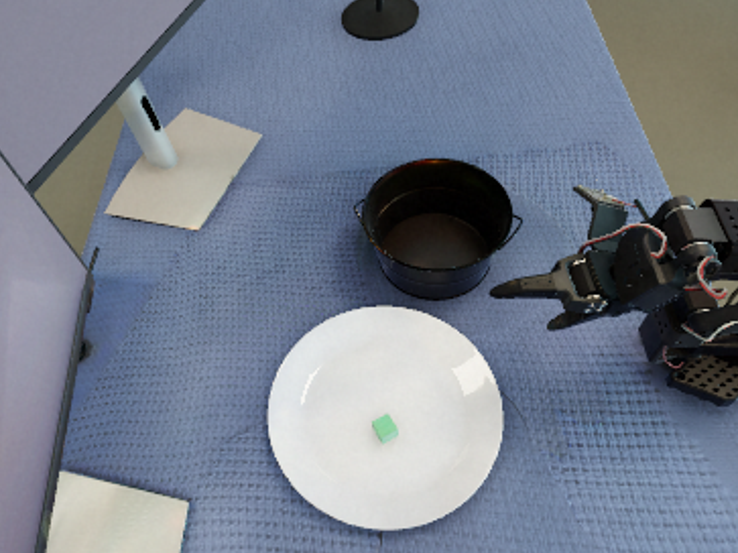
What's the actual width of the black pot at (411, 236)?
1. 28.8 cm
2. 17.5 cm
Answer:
2. 17.5 cm
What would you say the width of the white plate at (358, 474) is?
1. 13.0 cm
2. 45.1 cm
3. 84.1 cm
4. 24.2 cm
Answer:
4. 24.2 cm
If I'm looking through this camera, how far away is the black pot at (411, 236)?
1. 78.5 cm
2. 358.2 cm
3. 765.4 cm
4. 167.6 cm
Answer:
1. 78.5 cm
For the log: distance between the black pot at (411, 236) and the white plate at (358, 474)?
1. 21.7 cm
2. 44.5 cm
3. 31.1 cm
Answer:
3. 31.1 cm
